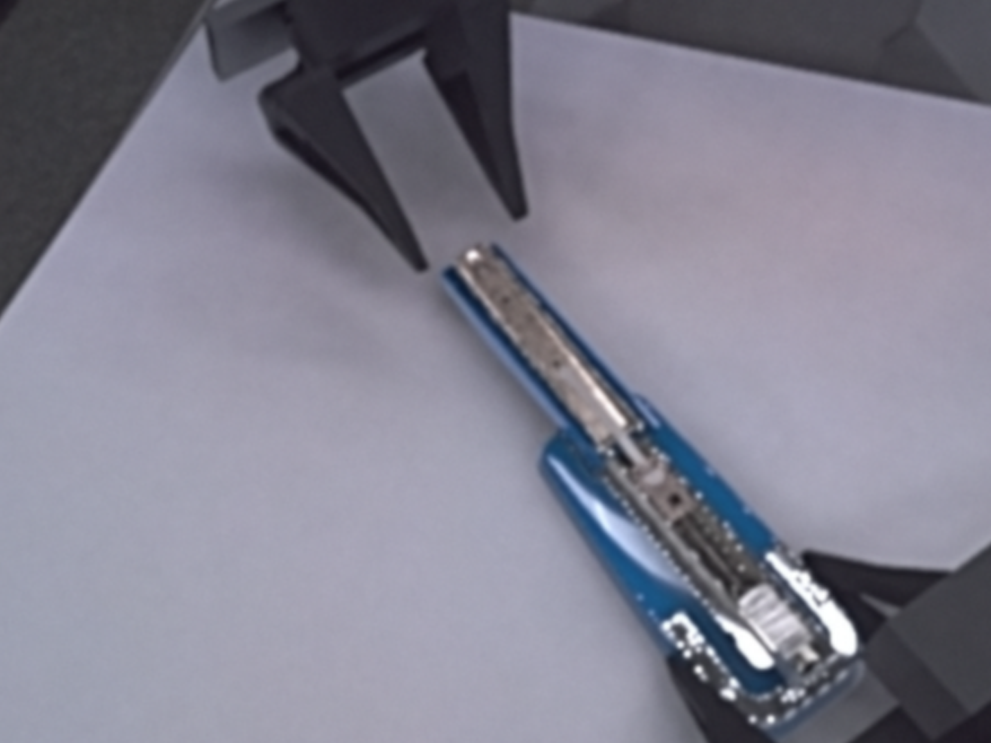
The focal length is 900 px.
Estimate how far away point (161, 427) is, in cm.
37.4
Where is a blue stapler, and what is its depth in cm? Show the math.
Location: (689, 545)
Endpoints: (582, 539), (686, 442)
Apparent size = √((686 − 582)² + (539 − 442)²) = 142 px
Actual size ≈ 5.4 cm
Depth = focal length × actual size / apparent size = 900 × 5.4 / 142 = 34.2 cm
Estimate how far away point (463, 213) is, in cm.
41.2
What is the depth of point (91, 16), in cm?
146.4
